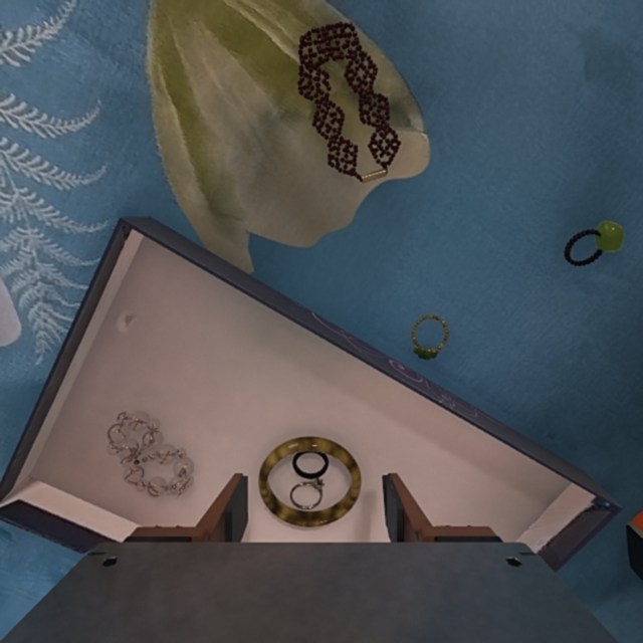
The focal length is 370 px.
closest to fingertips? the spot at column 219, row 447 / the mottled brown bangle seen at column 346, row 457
mottled brown bangle seen at column 346, row 457

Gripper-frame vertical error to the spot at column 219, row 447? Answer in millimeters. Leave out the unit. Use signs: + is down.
-16

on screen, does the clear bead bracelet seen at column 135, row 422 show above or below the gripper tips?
Above

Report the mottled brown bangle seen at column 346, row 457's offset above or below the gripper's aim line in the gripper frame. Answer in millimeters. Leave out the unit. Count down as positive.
-13

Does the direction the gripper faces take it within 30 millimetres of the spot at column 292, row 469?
Yes

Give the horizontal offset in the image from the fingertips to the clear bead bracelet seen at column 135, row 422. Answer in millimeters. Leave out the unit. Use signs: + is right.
-103

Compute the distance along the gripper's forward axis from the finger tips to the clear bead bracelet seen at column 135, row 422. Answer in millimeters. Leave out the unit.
13

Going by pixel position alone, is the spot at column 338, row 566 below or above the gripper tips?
Below

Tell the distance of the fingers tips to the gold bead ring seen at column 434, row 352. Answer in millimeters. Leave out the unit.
102

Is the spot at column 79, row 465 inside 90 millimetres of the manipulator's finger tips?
No

